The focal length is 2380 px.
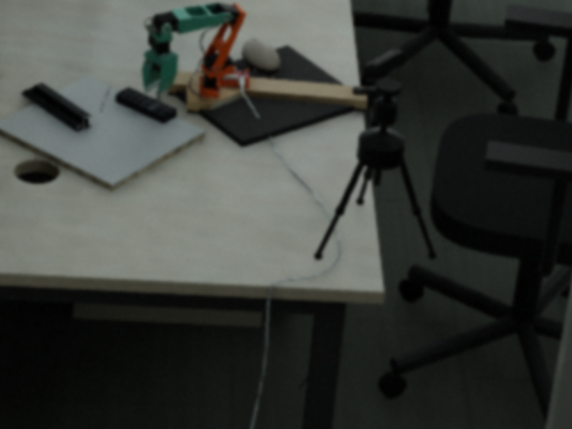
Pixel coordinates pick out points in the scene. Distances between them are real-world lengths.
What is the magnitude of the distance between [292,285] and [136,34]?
892 millimetres

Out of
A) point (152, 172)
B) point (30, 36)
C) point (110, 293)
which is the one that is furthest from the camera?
point (30, 36)

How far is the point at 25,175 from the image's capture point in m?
5.638

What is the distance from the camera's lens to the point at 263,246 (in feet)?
13.483

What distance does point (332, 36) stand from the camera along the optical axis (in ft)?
15.644

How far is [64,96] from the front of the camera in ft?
14.607

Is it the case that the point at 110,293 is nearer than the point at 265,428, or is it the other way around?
the point at 110,293

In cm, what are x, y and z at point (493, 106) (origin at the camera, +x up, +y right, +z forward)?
(27.6, 53.1, 609.7)

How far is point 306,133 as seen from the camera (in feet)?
14.570

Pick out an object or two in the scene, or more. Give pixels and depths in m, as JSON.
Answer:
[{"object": "grey board", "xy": [142, 143], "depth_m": 4.331}, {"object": "black slotted holder", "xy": [166, 112], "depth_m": 4.401}, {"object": "black profile", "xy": [60, 106], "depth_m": 4.383}, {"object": "mouse", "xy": [263, 53], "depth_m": 4.596}]

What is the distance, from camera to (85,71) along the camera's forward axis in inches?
179.82

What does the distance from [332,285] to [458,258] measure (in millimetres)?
1499

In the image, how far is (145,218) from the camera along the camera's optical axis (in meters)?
4.154

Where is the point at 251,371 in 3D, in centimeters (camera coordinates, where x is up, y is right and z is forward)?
(-33.4, -7.3, 506.0)

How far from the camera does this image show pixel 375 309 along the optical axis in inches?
208.30

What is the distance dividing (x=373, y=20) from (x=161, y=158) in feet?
6.598

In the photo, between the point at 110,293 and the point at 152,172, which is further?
the point at 152,172

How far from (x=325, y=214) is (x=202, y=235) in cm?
23.6
